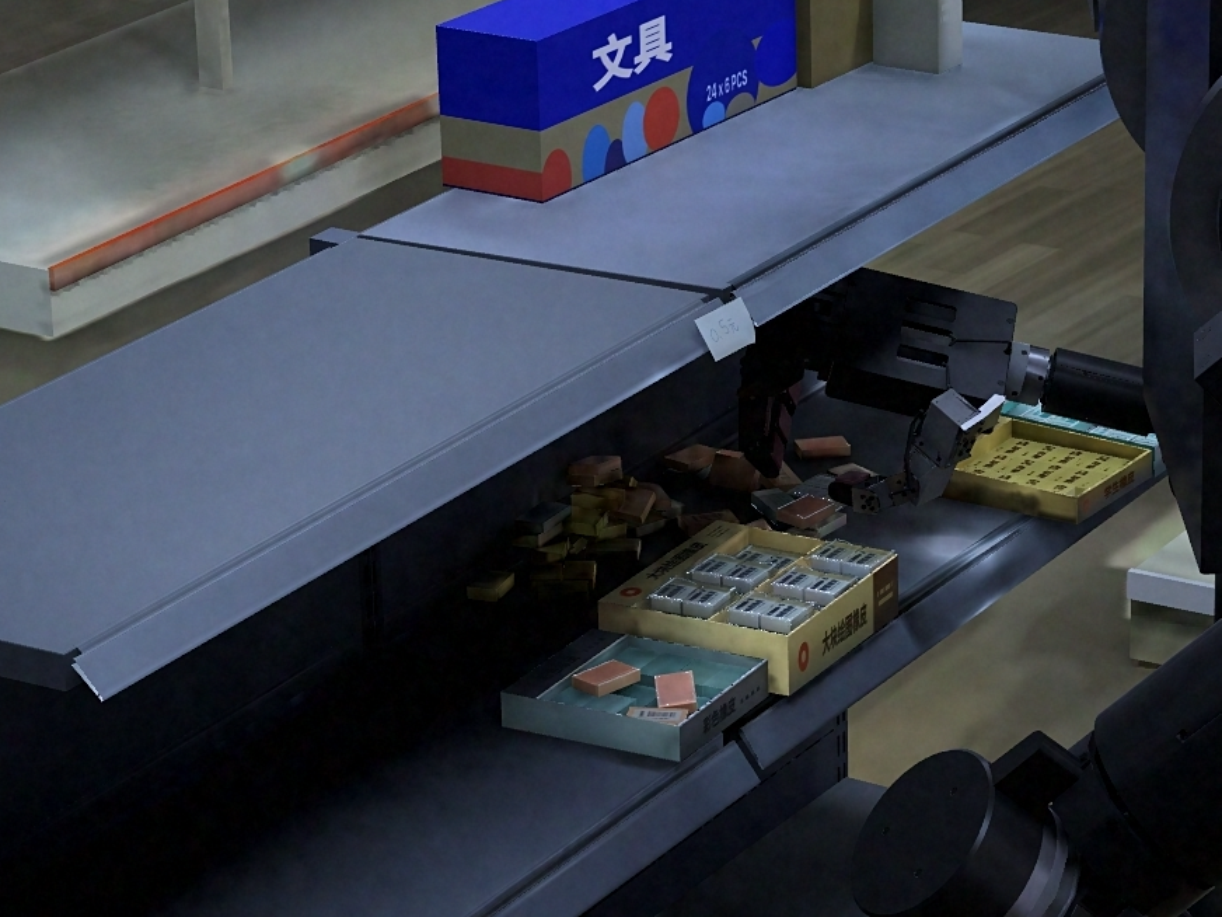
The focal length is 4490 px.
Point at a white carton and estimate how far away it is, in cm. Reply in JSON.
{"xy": [900, 13], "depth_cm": 350.5}
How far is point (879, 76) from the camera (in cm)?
350.5
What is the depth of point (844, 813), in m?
3.875
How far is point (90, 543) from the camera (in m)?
2.624
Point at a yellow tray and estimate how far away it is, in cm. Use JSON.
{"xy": [977, 483], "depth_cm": 350.8}
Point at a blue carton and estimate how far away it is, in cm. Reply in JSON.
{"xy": [611, 27], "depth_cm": 325.5}
